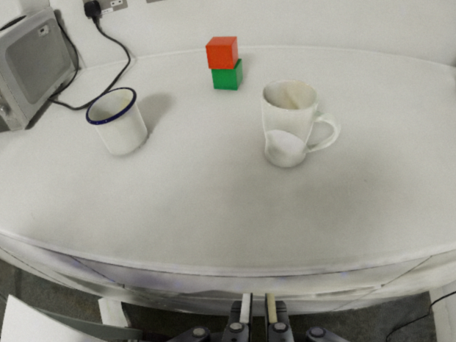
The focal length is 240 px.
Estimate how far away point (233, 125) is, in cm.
40.2
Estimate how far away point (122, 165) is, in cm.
34.9
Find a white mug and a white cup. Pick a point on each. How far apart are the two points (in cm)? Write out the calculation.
White mug: pixel (291, 123), depth ≈ 27.4 cm
White cup: pixel (117, 136), depth ≈ 32.9 cm
Gap in the image plane ≈ 25.6 cm
Depth gap = 32.9 - 27.4 = 5.5 cm
Distance = √(gap in the image plane² + depth gap²) = √(25.6² + 5.5²) = 26.2 cm
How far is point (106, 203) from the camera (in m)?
0.302
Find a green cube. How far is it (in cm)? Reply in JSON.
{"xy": [229, 81], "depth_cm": 45.7}
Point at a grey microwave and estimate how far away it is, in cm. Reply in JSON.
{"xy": [29, 49], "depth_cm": 37.7}
